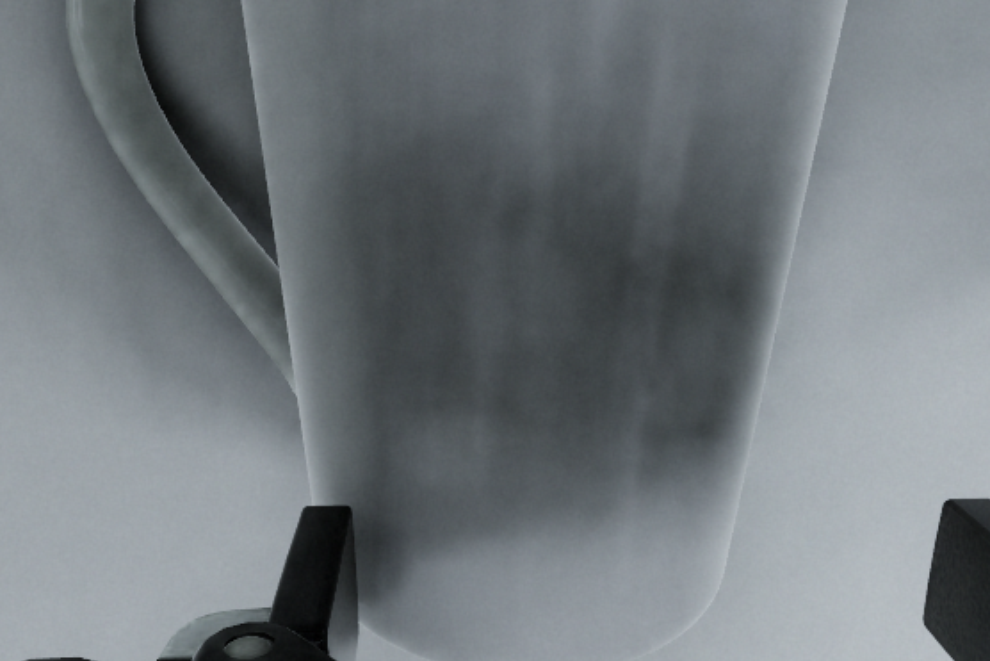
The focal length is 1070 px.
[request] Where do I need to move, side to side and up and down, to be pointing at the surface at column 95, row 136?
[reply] The alignment correction needed for the surface at column 95, row 136 in the gripper's own frame is 9.1 cm left and 5.7 cm up.
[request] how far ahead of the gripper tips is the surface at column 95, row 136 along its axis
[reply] Along the gripper's pointing direction, the surface at column 95, row 136 lies ahead of the fingertips by 4.5 cm.
